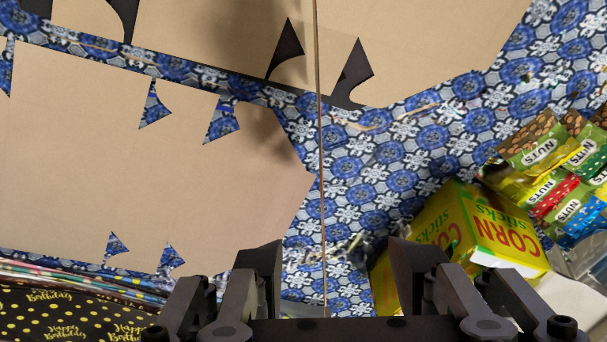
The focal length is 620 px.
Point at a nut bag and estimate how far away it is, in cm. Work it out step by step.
Pixel: (525, 154)
Edges: (513, 167), (565, 129)
Span in pixels = sqrt((565 - 513)^2 + (167 - 129)^2) = 64 px
Actual span ≈ 7.2 cm
Distance = focal length * actual span / span in pixels = 620 * 7.2 / 64 = 69.8 cm
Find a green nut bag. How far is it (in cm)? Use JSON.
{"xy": [593, 154], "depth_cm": 71.3}
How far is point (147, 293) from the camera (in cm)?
85.9
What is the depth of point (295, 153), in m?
0.724
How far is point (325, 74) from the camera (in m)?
0.629
